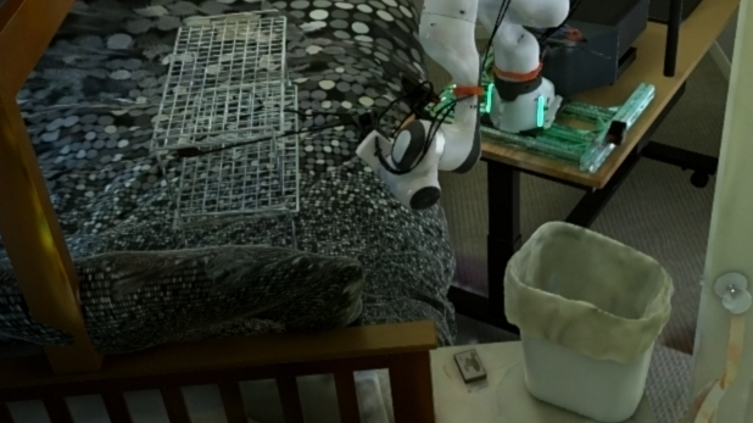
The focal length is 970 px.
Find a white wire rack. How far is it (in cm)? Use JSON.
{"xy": [226, 221], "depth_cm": 195.4}
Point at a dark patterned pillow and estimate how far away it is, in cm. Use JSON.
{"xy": [140, 318], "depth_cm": 159.2}
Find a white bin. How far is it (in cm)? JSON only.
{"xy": [611, 302], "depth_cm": 180.5}
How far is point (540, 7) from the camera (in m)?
2.268
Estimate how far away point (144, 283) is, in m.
1.581
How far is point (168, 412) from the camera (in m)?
1.724
